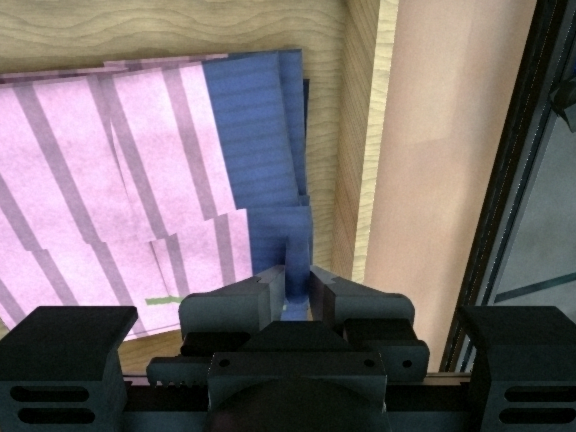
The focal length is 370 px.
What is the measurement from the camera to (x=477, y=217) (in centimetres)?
27.7

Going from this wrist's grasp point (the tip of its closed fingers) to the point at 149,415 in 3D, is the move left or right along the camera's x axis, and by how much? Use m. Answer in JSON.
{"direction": "left", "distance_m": 0.049}

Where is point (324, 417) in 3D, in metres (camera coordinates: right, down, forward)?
(0.009, 0.048, 0.087)

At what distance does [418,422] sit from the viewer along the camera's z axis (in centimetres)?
11.6

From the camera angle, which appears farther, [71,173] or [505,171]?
[505,171]

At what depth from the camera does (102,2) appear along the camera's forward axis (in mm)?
150

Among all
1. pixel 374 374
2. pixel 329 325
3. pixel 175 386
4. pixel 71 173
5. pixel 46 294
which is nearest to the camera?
pixel 374 374

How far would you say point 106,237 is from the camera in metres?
0.184

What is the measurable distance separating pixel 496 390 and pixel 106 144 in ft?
0.549

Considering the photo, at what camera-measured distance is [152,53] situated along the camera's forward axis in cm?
16.4

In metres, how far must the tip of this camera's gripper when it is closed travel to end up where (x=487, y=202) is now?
0.156

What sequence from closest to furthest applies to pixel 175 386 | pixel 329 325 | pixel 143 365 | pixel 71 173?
pixel 175 386 → pixel 329 325 → pixel 71 173 → pixel 143 365

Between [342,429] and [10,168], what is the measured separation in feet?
0.532

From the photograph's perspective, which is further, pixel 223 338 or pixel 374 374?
pixel 223 338

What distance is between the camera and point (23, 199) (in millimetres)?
166

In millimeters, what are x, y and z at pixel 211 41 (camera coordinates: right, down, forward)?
(-34, -78, 167)

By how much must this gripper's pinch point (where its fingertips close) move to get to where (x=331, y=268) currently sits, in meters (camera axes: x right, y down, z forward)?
(0.025, 0.006, 0.052)

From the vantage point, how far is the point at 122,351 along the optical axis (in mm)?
242

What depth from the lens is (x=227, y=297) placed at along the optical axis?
0.132 meters

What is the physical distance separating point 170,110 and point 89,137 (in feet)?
0.115

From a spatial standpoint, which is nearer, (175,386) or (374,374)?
(374,374)

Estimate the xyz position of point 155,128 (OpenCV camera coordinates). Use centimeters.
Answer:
(-5.7, -3.8, 16.1)

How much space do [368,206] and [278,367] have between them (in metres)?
0.113

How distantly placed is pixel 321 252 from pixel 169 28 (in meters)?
0.157

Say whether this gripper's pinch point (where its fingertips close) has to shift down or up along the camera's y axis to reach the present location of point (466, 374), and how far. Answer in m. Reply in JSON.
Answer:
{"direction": "down", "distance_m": 0.025}

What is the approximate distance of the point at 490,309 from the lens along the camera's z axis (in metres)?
0.122
